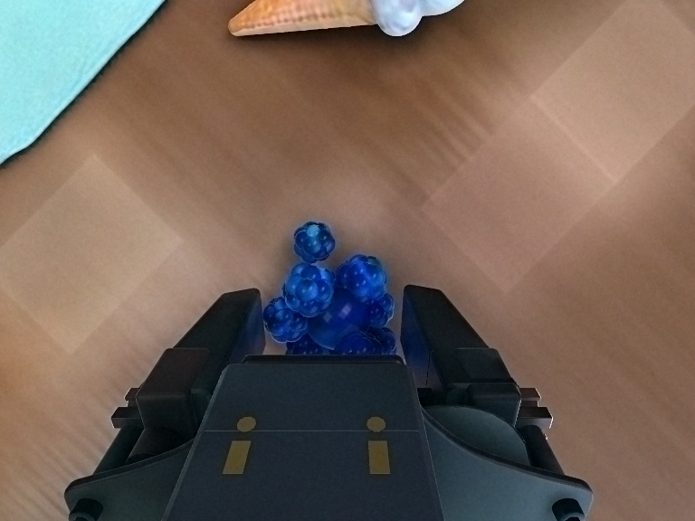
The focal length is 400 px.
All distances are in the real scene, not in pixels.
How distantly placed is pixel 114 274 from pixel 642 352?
0.218m

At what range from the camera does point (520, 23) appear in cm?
16.3

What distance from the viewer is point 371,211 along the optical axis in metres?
0.164

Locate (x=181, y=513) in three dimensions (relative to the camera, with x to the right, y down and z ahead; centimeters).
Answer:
(-1.6, 2.4, 3.9)

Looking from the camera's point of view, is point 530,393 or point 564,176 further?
point 564,176

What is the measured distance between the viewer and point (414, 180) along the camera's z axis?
0.537 feet

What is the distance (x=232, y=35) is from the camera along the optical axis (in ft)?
0.531

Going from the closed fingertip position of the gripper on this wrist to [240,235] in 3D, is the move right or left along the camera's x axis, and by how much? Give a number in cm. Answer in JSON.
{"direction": "left", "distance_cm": 3.9}

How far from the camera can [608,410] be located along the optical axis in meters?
0.166

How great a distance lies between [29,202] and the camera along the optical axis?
0.162m

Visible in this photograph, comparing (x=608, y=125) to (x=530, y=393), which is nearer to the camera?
(x=530, y=393)

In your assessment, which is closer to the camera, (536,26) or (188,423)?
(188,423)

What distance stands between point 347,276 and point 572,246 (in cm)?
9.6

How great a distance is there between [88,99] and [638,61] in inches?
8.77

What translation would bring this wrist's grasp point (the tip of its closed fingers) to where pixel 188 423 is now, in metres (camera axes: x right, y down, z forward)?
(-0.029, 0.014, -0.046)

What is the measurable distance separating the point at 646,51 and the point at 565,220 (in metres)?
0.076

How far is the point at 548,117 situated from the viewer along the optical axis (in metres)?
0.164

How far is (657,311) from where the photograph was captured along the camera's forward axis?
165 mm

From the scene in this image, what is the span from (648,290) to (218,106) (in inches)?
7.50

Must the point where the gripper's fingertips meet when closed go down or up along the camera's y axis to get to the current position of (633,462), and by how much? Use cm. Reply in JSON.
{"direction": "down", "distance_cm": 6.2}

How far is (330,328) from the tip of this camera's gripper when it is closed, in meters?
0.003

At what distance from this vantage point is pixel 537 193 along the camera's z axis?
16.4cm

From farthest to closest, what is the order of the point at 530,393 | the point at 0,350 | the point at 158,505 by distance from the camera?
the point at 0,350, the point at 530,393, the point at 158,505

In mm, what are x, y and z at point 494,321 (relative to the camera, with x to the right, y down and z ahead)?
(60, 25, 165)

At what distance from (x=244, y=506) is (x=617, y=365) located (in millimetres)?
176

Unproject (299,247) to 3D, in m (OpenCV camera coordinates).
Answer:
(-0.017, -0.005, 0.145)

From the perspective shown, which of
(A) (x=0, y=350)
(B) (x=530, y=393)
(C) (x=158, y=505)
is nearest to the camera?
(C) (x=158, y=505)
